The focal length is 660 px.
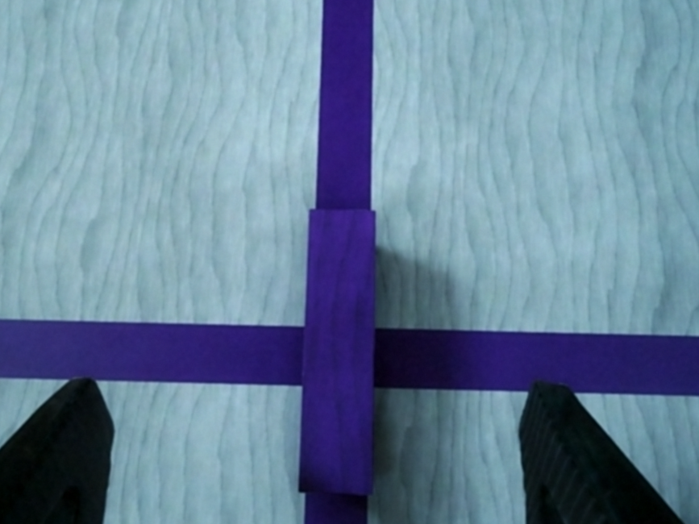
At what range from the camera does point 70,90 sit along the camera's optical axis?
0.17 metres

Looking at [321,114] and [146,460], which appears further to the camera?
[321,114]

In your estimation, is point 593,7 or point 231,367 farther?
point 593,7

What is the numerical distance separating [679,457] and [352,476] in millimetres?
79

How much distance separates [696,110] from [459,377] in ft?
0.31

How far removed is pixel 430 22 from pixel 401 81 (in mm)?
20

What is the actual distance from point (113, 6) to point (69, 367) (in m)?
0.10

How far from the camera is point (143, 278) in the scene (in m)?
0.16

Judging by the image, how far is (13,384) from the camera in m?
0.15

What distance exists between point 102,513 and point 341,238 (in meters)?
0.07

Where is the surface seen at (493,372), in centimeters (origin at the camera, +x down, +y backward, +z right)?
(2.6, -15.5, 3.4)

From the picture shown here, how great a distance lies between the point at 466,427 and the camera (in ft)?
0.50

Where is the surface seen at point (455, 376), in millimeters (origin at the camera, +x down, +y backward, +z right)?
(27, -155, 25)

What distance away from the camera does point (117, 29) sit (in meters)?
0.18

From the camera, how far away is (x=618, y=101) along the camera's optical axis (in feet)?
0.56

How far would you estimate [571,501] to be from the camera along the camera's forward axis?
0.08m

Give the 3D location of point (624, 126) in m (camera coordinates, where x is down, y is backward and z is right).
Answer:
(-0.035, -0.170, 0.071)

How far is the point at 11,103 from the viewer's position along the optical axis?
0.17 meters

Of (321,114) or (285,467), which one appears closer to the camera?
(285,467)

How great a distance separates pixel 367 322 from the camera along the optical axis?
5.17 inches
